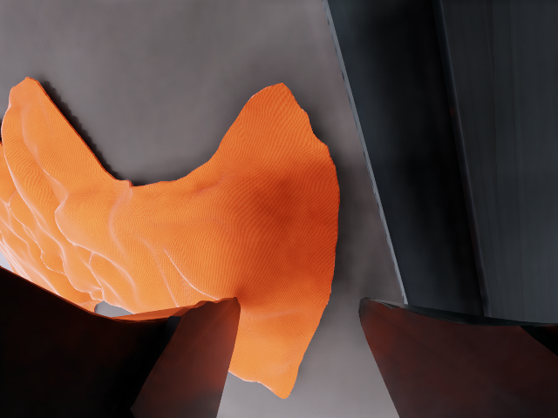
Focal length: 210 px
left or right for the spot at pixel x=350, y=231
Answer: right
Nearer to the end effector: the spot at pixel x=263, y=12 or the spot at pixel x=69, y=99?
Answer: spot at pixel x=263, y=12
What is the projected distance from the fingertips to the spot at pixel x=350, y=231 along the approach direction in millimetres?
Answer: 14
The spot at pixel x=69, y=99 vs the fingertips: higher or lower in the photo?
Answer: higher
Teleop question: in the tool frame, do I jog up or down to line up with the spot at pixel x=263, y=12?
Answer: up
